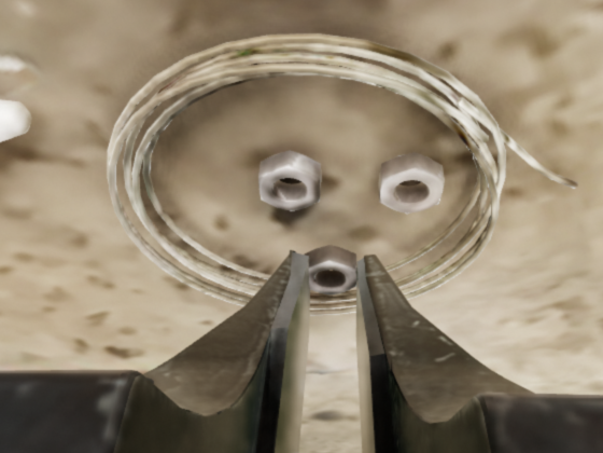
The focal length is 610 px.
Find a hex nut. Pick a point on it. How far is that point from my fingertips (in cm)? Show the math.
Where the fingertips would meet: pixel (330, 250), depth ≈ 14.2 cm
Hex nut: pixel (297, 200), depth ≈ 13.7 cm
Ahead = object depth - fingertip depth = 13.7 - 14.2 = -0.5 cm
Right of the fingertips ≈ -0.7 cm
Down from the fingertips ≈ -1.2 cm
Straight-line distance = sqrt(ahead^2 + right^2 + down^2) = sqrt((-0.5)^2 + (-0.7)^2 + (-1.2)^2) = 1.5 cm
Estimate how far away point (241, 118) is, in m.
0.126
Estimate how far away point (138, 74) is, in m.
0.117
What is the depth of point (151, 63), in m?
0.115
